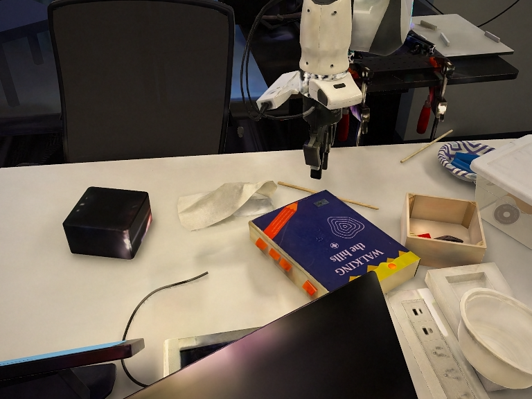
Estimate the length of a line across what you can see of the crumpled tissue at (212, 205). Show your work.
Physical size ≈ 19.7 cm
Edges: (178, 214), (275, 190)
Size in the image = √((275 - 178)² + (214 - 190)²) = 100 px
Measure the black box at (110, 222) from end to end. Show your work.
Physical size ≈ 14.7 cm
Edges: (65, 218), (148, 226)
Size in the image = √((148 - 65)² + (226 - 218)²) = 83 px
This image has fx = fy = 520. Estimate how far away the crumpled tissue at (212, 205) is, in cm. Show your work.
Distance from the camera = focal length × physical size / size in the image = 520 × 19.7 / 100 = 102.4 cm
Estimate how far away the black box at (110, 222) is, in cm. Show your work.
Distance from the camera = focal length × physical size / size in the image = 520 × 14.7 / 83 = 92.1 cm
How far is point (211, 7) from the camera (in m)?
1.206
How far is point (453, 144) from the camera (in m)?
1.176
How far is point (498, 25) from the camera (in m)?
2.232
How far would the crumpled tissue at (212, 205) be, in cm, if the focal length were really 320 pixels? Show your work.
Distance from the camera = focal length × physical size / size in the image = 320 × 19.7 / 100 = 63.0 cm
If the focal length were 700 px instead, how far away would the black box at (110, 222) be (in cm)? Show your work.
Distance from the camera = focal length × physical size / size in the image = 700 × 14.7 / 83 = 124.0 cm
